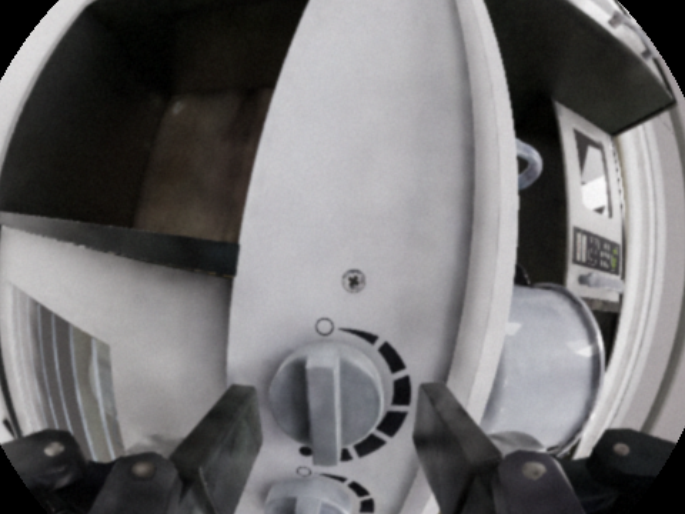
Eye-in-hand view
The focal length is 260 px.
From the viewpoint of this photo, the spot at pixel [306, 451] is 9.0 centimetres away.
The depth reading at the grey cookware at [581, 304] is 10.8 centimetres.
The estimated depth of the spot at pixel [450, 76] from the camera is 9.8 centimetres.
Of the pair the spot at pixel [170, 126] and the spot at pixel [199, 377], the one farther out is the spot at pixel [170, 126].
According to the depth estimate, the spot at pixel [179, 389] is 9.9 centimetres from the camera.
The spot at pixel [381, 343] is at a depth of 9.3 centimetres.
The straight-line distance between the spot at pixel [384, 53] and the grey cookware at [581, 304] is 17.1 centimetres.
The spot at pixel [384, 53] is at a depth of 9.8 centimetres.
